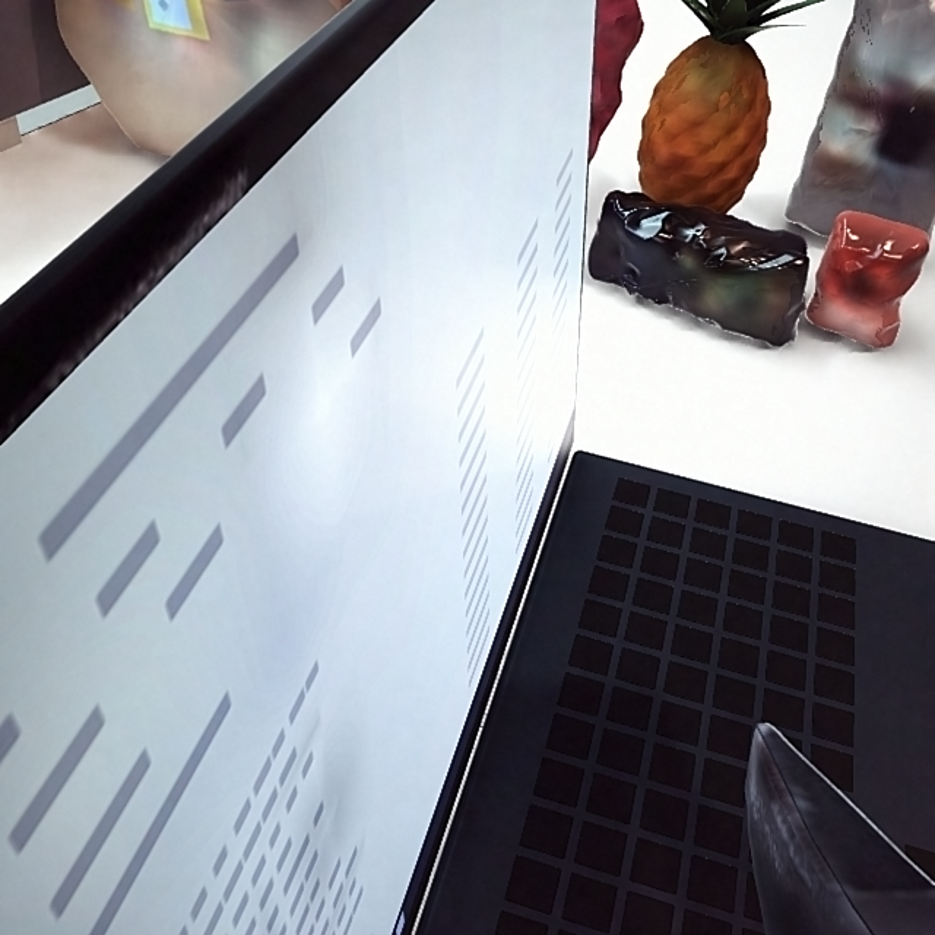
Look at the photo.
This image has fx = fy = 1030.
**Question:** Gripper pointing at the spot at <211, 344> with under 2 cm of offset from its axis? True or false?
**Answer:** False.

**Question:** Please report the up or down distance, in the wrist camera image, between the gripper's pointing line and the spot at <590, 821>.
**Answer:** Down by 19.0 cm.

**Question:** In which lateral direction, left or right, does the spot at <618, 783> sit relative to the gripper?
**Answer:** Right.

**Question:** How much farther forward along the gripper's pointing direction is the spot at <590, 821> than the fingertips?
**Answer:** 15.3 cm.

**Question:** What's the along-axis gap between the gripper tips and the spot at <211, 344>?
**Answer:** 4.1 cm.

